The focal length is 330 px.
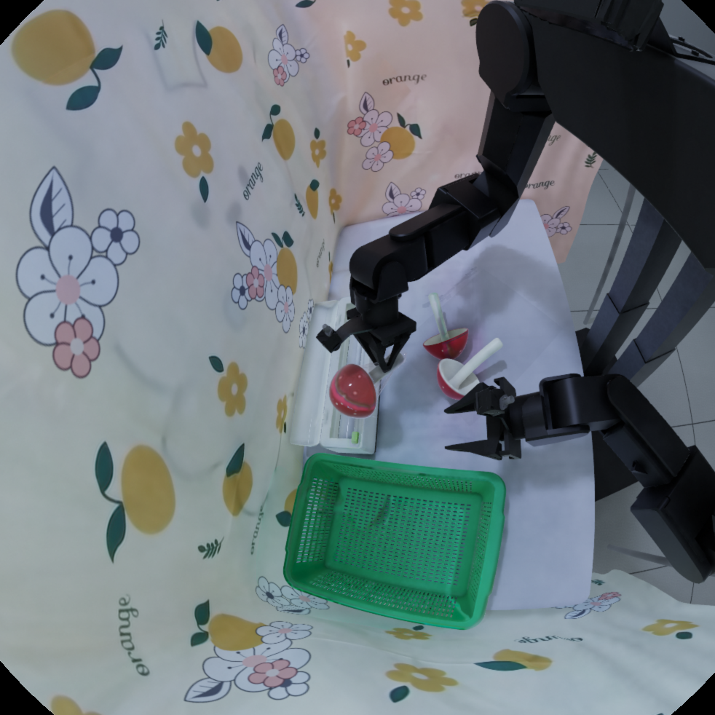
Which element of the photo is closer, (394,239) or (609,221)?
(394,239)

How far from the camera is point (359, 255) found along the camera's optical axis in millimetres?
440

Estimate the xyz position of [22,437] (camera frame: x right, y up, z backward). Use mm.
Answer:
(-223, -54, -132)

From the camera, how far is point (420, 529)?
1.783ft

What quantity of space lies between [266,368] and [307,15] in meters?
0.74

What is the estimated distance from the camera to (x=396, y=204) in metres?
0.89

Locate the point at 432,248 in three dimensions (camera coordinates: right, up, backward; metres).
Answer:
(0.112, 0.162, -0.460)

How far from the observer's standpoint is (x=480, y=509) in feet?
1.71

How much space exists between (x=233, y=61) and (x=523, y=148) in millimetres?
458

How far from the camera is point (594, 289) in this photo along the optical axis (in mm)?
1319

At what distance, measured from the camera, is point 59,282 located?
17.9cm

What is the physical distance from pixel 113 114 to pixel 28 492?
0.32 metres

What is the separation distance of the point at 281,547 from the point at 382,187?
939 millimetres

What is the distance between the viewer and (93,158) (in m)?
0.18

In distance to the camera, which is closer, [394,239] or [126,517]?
[126,517]

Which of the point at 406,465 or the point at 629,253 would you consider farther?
the point at 406,465

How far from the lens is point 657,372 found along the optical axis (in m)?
1.04

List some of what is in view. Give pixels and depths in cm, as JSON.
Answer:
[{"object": "green basket", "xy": [308, 572], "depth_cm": 52.3}, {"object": "wrapped red mushroom", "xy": [361, 380], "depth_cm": 50.8}]
